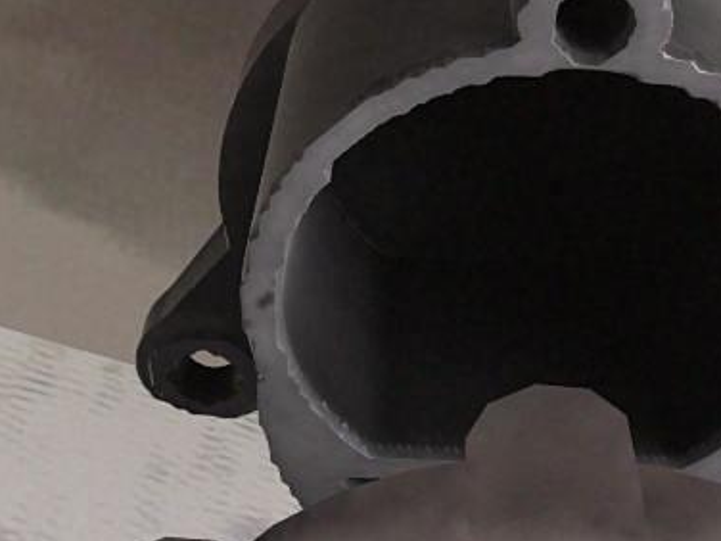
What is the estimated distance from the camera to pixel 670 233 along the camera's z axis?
0.193 meters

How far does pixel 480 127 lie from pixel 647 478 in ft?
0.330

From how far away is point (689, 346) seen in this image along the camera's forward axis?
0.175 m

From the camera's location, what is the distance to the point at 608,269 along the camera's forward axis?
7.78 inches

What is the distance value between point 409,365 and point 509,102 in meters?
0.045

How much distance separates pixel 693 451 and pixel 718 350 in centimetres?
1.8

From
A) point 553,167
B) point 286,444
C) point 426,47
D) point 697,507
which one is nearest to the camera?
point 697,507

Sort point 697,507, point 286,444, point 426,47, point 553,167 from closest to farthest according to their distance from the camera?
point 697,507
point 426,47
point 286,444
point 553,167

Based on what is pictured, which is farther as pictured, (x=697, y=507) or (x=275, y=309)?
(x=275, y=309)

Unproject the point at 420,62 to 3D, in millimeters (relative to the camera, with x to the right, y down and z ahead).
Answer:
(7, -23, 125)

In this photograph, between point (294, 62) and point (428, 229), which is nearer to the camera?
point (294, 62)

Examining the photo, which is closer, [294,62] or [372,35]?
[372,35]

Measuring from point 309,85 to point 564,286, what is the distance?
0.070 m

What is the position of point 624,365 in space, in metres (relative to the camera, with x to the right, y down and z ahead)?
(0.043, 0.015, 0.178)

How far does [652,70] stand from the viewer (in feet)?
0.398

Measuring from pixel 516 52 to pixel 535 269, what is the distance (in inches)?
3.19

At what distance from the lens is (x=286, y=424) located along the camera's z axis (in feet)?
0.520

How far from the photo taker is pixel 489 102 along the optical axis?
0.589ft

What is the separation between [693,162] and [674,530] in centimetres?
11.0

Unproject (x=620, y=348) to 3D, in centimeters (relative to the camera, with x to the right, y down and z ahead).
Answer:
(4.3, 1.3, 18.1)

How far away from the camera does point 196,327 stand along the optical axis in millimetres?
222

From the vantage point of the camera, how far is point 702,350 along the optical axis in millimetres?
172

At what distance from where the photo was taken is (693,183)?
7.35 inches
